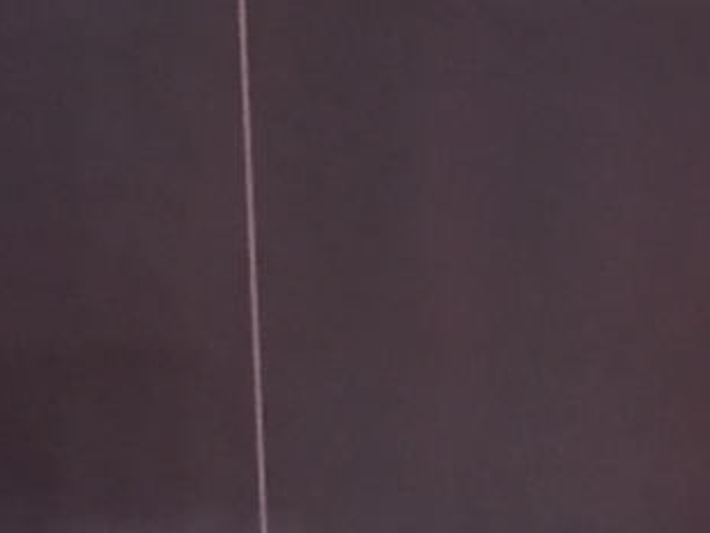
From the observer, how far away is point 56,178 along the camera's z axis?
0.308 feet

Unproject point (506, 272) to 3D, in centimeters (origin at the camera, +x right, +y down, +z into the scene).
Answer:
(0.9, 0.0, 9.5)

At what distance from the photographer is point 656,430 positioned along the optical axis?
9.8 centimetres

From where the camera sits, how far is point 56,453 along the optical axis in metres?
0.099

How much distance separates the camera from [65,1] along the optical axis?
0.091 metres

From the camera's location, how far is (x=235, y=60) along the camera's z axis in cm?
9.2

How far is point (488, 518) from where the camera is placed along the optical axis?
10.0 centimetres

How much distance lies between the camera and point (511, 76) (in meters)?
0.092

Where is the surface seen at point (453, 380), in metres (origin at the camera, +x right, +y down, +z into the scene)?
(0.006, 0.007, 0.097)

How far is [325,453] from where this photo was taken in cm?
9.9

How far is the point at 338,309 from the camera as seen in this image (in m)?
0.096

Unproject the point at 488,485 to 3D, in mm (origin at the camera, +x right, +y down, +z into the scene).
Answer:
(8, 14, 99)
